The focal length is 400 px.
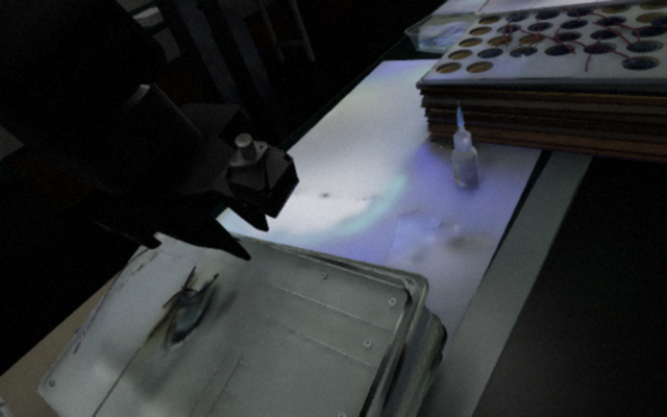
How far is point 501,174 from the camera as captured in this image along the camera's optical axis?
19.62 inches

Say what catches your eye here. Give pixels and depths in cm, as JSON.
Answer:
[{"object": "grey rail", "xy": [469, 351], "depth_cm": 34.3}, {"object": "white speaker tray", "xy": [492, 71], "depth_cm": 48.6}, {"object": "glue bottle", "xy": [469, 166], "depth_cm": 47.6}]

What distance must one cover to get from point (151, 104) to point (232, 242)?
0.357 feet

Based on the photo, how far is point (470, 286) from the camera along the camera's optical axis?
39.1 centimetres

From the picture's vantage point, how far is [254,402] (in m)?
0.259

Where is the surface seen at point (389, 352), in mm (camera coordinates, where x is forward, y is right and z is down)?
(238, 33, 86)

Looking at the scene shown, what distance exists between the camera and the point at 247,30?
0.896 meters

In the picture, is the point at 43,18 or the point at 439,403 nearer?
the point at 43,18

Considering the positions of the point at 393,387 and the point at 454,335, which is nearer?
the point at 393,387

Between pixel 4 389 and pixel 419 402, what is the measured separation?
1.598 ft

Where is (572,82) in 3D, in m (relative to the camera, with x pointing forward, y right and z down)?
(0.425, 0.254, -0.133)

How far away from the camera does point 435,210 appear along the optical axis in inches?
19.13

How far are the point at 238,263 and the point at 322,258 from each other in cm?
7.9

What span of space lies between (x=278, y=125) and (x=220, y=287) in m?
0.748

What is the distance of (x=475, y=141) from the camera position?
0.562 metres

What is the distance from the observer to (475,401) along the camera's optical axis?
0.312 metres

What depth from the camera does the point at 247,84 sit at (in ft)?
3.146

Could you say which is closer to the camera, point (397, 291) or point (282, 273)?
point (397, 291)
